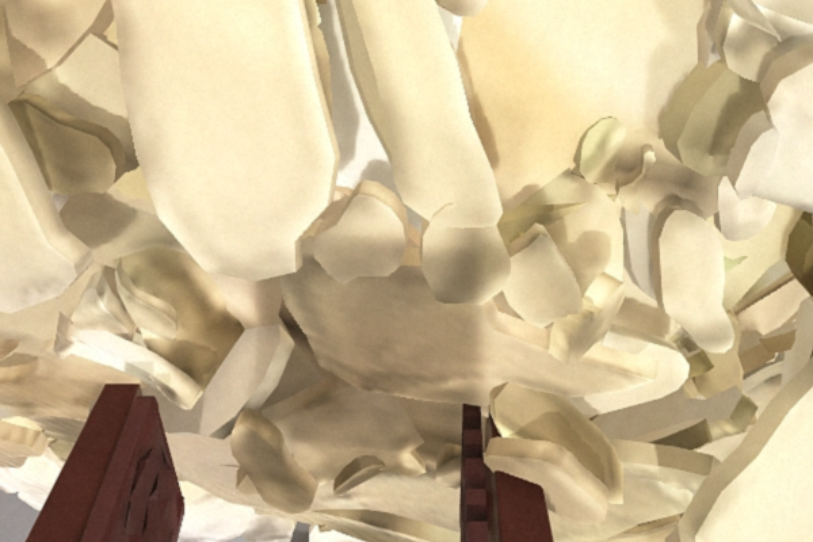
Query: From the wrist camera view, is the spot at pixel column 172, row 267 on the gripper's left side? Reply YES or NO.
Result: YES
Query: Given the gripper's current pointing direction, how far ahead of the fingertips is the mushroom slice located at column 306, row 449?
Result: ~0.5 cm
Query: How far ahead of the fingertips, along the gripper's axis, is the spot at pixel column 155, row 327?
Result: ~1.1 cm
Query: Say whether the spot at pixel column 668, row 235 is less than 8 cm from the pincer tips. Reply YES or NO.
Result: YES
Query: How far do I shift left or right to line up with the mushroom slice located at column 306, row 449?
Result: left: 0.3 cm
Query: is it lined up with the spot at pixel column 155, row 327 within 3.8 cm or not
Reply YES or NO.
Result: YES
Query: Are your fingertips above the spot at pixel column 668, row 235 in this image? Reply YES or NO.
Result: NO
